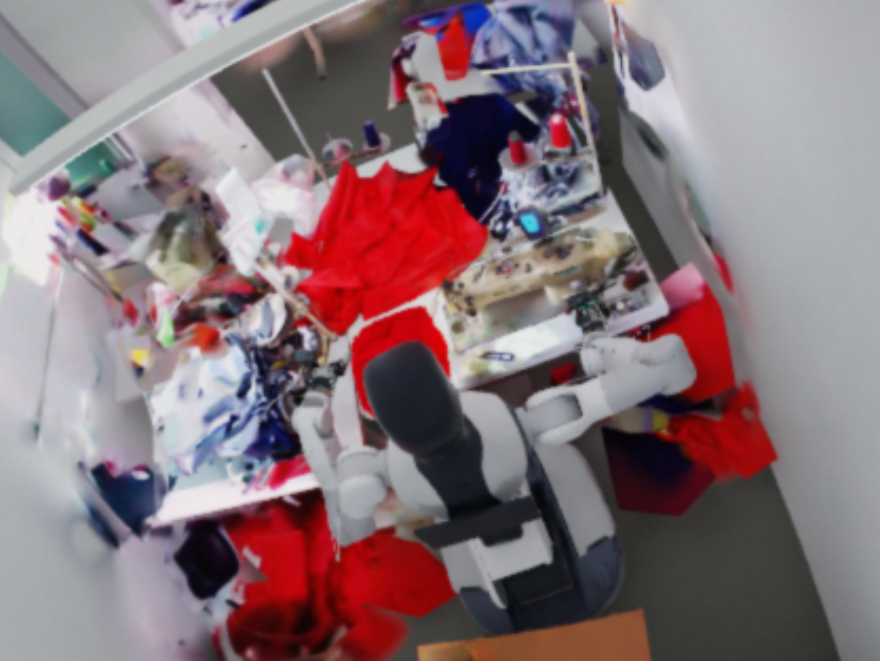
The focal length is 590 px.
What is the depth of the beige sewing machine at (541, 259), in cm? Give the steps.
Real size ≈ 45.2 cm
Edges: (464, 318), (584, 228)
Size in the image = sqrt((584 - 464)^2 + (318 - 228)^2) = 150 px
Distance = focal length * real size / size in the image = 590 * 45.2 / 150 = 177.8 cm
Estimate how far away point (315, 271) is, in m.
1.883
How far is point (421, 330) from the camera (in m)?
1.879
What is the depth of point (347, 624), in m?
2.051
